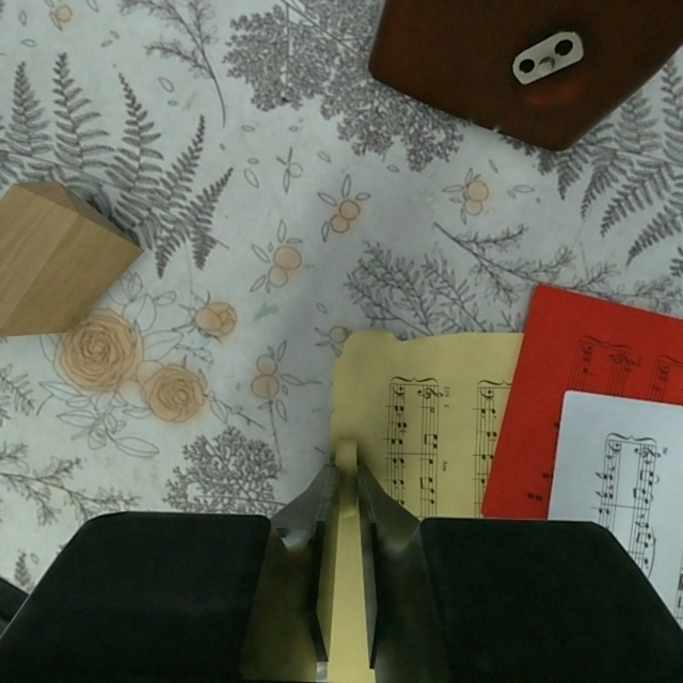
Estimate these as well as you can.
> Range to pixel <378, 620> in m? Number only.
0.069
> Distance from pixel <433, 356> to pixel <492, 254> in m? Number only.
0.056
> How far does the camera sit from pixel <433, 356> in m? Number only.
0.143
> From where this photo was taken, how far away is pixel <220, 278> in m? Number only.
0.145
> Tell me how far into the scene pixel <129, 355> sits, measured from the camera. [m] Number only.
0.145
